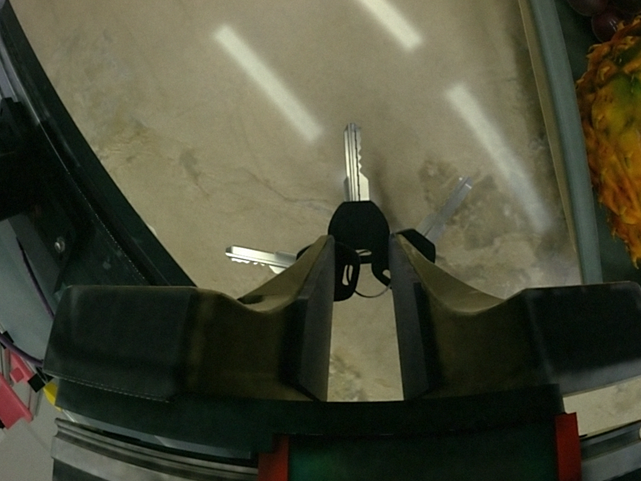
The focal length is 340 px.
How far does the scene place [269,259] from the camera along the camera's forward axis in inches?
5.94

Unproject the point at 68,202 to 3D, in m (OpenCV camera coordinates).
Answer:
(-0.229, -0.036, 0.251)

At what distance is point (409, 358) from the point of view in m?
0.101

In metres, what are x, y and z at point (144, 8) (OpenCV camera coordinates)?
(-0.129, -0.169, 0.186)

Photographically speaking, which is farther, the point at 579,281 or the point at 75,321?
the point at 579,281

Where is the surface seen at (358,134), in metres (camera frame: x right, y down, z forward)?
(0.016, -0.045, 0.139)

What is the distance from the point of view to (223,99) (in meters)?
0.196

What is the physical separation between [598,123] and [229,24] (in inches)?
7.89

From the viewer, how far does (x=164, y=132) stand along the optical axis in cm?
21.6

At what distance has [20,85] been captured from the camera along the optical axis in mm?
243

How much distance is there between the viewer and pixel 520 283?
18.2 cm

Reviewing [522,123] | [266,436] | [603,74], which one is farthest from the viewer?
[522,123]

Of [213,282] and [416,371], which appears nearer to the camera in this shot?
[416,371]

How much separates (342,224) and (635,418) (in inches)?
12.69

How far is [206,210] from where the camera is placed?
0.227 m

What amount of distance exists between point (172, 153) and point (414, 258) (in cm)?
18.7

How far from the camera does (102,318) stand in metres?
0.033

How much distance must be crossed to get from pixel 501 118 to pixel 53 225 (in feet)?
1.200

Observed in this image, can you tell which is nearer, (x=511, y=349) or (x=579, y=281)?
(x=511, y=349)

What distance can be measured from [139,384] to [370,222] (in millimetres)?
125

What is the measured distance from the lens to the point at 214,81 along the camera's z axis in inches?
7.59

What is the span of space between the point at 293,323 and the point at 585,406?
0.275 metres

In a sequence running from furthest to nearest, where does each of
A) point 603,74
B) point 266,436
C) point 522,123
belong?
point 522,123 → point 603,74 → point 266,436
